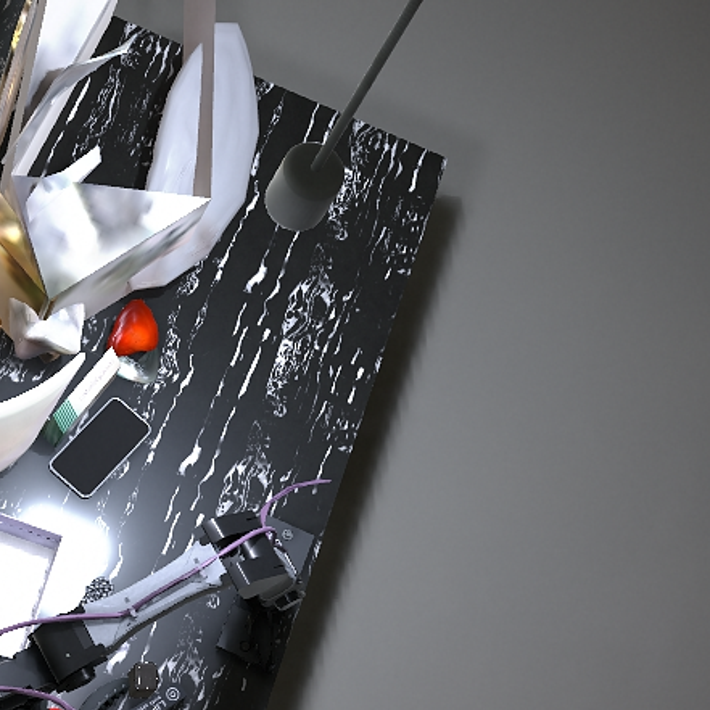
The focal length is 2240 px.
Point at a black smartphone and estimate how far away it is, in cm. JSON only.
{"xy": [108, 438], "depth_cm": 315.2}
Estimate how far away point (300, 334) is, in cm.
330.0
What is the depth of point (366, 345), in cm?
332.1
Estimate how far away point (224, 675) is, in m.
3.08
